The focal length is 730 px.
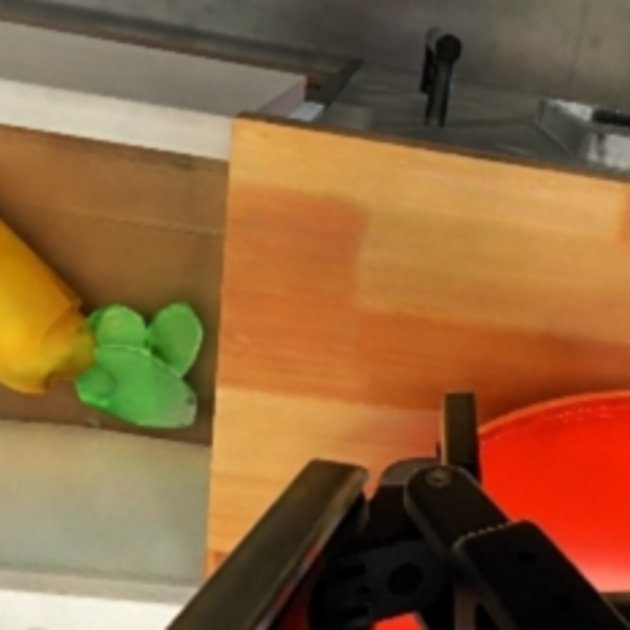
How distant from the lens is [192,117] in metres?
0.206

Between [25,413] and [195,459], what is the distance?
7.8 cm

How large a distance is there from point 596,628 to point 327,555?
42mm

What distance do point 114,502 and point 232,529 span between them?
0.273ft

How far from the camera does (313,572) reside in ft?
0.336

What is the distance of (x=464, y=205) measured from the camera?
0.628ft

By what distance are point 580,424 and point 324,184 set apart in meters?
0.102

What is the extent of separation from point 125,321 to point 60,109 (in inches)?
4.39

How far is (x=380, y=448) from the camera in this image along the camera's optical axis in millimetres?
223

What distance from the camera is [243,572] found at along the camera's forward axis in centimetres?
9.6

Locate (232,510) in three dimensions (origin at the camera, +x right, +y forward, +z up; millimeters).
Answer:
(-24, 237, -61)

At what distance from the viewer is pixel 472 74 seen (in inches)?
27.25

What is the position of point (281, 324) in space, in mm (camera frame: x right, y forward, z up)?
(-8, 211, -3)

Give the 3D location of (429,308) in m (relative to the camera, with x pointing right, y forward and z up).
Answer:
(0.033, 0.204, 0.002)

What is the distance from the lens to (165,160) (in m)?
0.296

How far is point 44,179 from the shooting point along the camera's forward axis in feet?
0.999

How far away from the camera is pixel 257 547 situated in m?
0.101

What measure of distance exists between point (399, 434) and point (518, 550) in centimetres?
12.9
